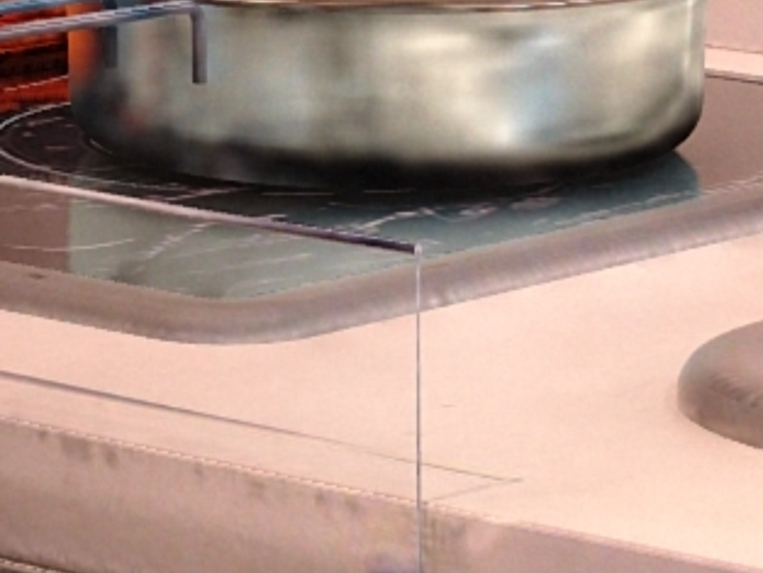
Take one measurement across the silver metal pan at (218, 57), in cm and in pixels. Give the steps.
Actual size: about 9.1 cm
Edge pixels: (68, 44), (704, 55)
Size in the image = sqrt((704 - 68)^2 + (55 - 44)^2) = 636 px
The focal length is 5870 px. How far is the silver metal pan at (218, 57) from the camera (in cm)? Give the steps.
Distance from the camera = focal length * actual size / size in the image = 5870 * 9.1 / 636 = 84.0 cm
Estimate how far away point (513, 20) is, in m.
0.818
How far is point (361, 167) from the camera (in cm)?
81.8
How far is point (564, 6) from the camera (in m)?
0.818
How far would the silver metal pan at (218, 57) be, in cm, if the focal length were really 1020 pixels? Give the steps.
Distance from the camera = focal length * actual size / size in the image = 1020 * 9.1 / 636 = 14.6 cm
